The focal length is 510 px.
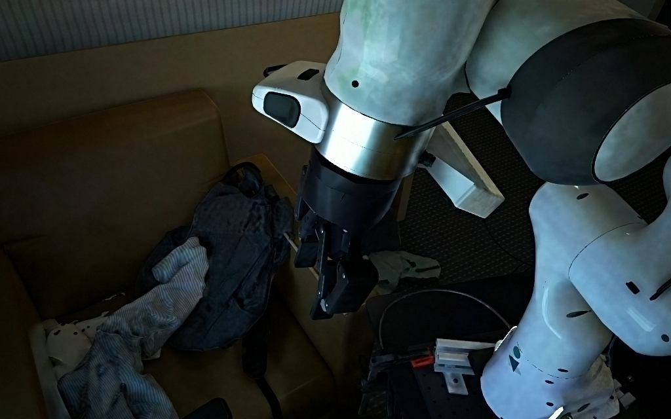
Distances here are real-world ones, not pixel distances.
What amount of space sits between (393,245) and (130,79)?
1.112m

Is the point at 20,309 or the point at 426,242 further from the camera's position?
the point at 426,242

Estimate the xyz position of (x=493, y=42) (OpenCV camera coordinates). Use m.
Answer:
(0.097, -0.102, 0.313)

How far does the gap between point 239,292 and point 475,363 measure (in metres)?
0.580

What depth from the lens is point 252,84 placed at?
148.9 cm

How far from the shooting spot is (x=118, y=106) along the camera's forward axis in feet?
4.381

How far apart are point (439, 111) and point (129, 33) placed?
1.129 metres

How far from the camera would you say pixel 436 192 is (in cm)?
240.6

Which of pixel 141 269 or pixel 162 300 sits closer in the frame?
pixel 162 300

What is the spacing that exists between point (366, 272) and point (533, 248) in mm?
1955

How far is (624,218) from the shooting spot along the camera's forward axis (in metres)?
0.591

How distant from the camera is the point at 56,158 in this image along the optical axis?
1.161m

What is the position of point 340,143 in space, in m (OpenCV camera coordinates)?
(0.003, -0.045, 0.345)

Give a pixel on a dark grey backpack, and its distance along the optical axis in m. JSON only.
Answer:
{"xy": [244, 259], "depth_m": 1.234}

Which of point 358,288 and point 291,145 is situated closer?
point 358,288

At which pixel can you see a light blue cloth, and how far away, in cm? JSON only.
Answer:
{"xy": [103, 397], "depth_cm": 102.7}

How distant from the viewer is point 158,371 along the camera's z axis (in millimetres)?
1217

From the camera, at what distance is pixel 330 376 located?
1270mm

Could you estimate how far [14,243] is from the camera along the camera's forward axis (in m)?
1.156
